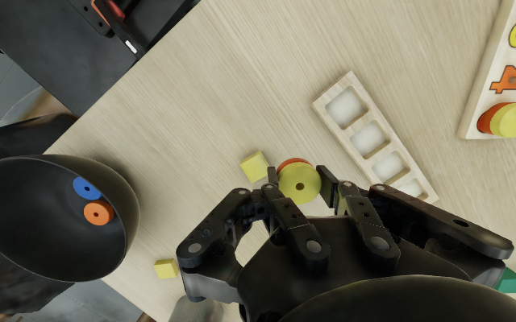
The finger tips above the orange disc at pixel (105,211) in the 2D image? yes
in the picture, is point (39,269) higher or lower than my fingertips lower
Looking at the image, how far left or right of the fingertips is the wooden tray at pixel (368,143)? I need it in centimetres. right by 10.9 centimetres
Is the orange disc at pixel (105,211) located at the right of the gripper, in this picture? no
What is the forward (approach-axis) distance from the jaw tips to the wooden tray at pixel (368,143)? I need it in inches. about 2.9 inches
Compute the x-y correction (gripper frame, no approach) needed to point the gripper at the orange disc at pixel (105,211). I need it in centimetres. left by 25.2 centimetres, down by 8.7 centimetres
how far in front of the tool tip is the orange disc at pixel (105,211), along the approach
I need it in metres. about 0.065 metres
